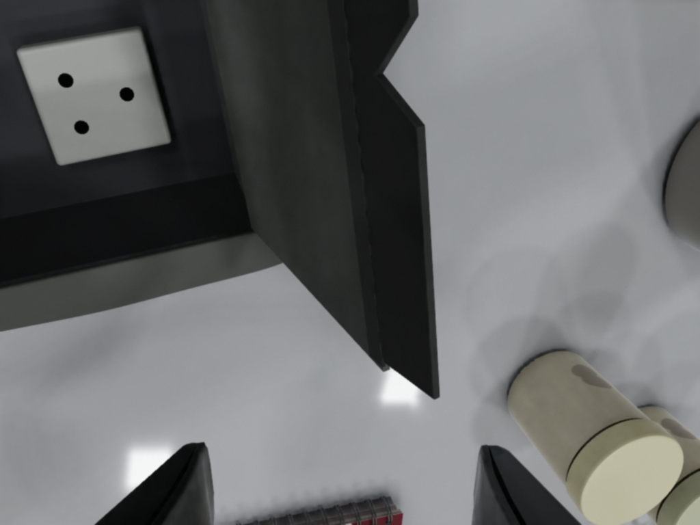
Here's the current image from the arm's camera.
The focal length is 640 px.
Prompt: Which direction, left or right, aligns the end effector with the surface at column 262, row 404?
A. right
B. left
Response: B

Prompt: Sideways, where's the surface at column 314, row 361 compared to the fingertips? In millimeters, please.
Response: left by 15 mm

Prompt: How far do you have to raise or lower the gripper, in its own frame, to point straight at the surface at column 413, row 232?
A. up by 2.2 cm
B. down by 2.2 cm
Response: A

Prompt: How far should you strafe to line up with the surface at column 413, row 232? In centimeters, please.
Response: right by 1.4 cm

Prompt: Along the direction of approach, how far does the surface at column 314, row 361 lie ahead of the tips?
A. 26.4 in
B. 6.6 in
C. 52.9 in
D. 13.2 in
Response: B

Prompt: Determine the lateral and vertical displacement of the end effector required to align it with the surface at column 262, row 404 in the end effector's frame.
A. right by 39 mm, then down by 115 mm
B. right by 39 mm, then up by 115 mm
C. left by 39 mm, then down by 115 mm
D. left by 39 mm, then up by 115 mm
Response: C

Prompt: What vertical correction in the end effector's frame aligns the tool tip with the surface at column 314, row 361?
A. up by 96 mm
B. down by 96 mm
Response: B

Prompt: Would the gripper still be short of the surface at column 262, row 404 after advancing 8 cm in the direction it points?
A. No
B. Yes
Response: B

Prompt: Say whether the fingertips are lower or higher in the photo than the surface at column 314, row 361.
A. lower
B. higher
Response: A

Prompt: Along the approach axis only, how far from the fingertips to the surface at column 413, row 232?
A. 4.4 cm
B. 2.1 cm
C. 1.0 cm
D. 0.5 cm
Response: A

